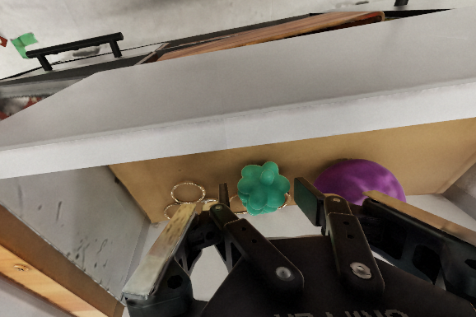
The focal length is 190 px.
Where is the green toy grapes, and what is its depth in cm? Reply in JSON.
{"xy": [268, 186], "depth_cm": 14.7}
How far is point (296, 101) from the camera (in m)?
0.065
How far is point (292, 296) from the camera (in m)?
0.061
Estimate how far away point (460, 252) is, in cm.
7.1
